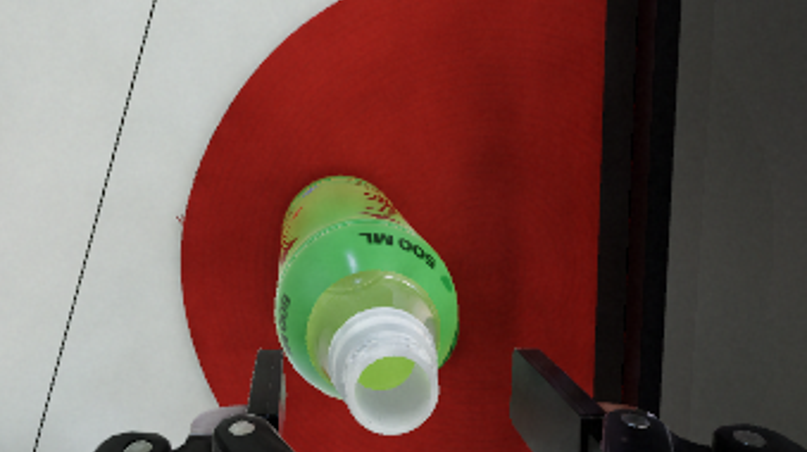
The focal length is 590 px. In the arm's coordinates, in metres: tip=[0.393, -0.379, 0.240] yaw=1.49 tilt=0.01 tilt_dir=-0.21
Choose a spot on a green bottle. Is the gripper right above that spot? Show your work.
Green bottle: at (372, 281)
Spot straight below the gripper: (342, 227)
Offset right in the image ≈ -0.003 m
Offset up in the image ≈ 0.018 m, ignoring height (the point only appears below the landing spot because of the viewpoint)
Image right, in the arm's axes = (cos(yaw), sin(yaw)) = (cos(1.49), sin(1.49)) = (0.081, 0.997)
Image up, in the arm's axes = (-sin(yaw), cos(yaw)) = (-0.997, 0.081)
Move = offset right × image right + offset up × image up = -0.003 × (0.081, 0.997) + 0.018 × (-0.997, 0.081) = (-0.018, -0.002) m
New position = tip + move = (0.393, -0.379) + (-0.018, -0.002) = (0.375, -0.381) m
Length of the move = √((-0.018)² + (-0.002)²) = 0.018 m
Lined up (within 0.02 m)? 0.018 < 0.02, so yes
